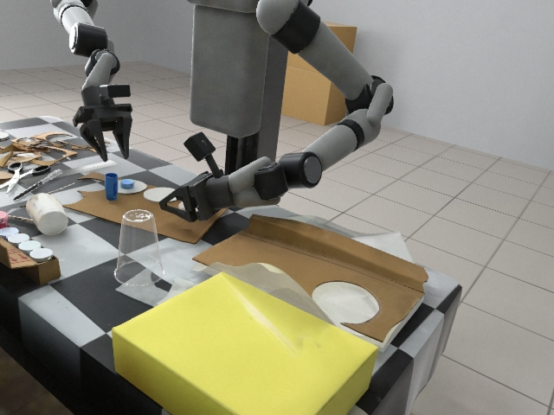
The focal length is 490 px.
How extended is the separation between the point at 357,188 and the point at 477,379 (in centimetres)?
125.9

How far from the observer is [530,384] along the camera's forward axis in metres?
1.267

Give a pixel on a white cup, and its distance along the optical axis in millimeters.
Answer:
(52, 216), 801 millimeters

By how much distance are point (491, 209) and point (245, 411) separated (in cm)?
215.4

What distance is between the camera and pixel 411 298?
725 mm

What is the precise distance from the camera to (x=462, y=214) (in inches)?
88.03

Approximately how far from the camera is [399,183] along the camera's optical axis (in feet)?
8.248

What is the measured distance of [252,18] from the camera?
3.421 feet

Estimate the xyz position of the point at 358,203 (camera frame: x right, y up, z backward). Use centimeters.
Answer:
(36.9, 1.8, -221.9)

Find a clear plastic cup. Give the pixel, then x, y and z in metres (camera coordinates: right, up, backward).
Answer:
(139, 245), at (-0.194, -0.053, -0.695)

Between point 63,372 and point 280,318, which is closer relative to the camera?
point 280,318

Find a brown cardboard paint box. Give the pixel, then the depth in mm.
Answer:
[48, 268], 693 mm

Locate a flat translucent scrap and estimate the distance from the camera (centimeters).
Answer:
(152,297), 69.2 centimeters

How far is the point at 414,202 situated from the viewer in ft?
7.554

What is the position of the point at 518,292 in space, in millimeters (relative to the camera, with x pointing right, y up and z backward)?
(819, -290, -1673)

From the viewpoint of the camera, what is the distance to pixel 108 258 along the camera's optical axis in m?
0.775

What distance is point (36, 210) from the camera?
80.2cm

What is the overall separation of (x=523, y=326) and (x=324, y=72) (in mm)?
1040

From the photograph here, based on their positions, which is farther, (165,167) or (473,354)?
(473,354)

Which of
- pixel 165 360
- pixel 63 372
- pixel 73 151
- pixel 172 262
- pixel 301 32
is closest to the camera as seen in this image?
pixel 165 360

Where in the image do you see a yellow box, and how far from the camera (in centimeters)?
(238, 360), 51.9 centimeters

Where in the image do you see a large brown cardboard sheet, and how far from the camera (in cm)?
(321,258), 80.1 cm

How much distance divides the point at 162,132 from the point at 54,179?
186.5cm
